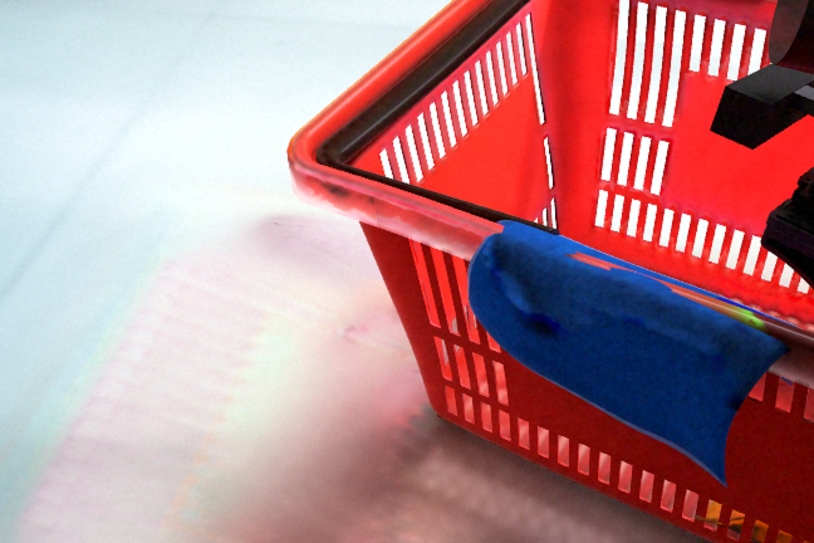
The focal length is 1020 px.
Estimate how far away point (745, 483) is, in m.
0.575
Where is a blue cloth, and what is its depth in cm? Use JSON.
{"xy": [643, 375], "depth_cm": 47.2}
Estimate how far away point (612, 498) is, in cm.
68.4
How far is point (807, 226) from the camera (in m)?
0.508
